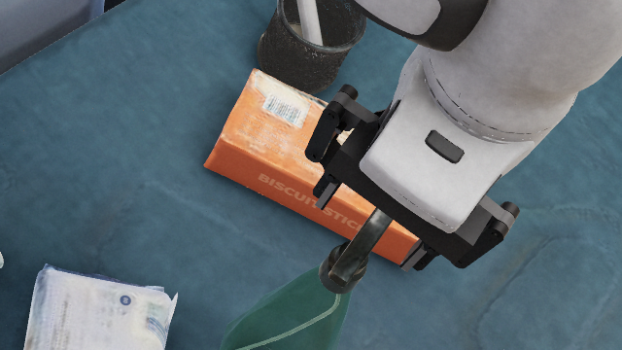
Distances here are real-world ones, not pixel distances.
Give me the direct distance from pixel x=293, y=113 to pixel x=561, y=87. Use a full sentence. Measured point to point, pixel x=293, y=113 and pixel x=561, y=87 are 0.60 meters apart.
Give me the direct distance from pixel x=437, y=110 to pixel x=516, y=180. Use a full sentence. As the crow flies, pixel x=437, y=110 to pixel x=516, y=180 is 0.66 meters.
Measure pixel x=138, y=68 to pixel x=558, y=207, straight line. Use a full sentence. Pixel x=558, y=207 lies at a distance from pixel x=138, y=68 of about 0.45 meters.
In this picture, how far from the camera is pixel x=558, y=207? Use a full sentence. The camera sees pixel x=558, y=207 at a depth of 1.35 meters.
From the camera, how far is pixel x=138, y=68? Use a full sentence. In this image, the depth of pixel x=138, y=68 is roughly 1.28 meters.
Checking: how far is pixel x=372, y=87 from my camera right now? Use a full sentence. The range from the camera to pixel x=372, y=87 is 1.35 meters.
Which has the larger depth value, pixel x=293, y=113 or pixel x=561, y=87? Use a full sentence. Comparing pixel x=293, y=113 with pixel x=561, y=87, the object at greater depth is pixel x=293, y=113.
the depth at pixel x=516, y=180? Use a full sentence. From where the picture was taken, pixel x=516, y=180 is about 1.35 meters away.
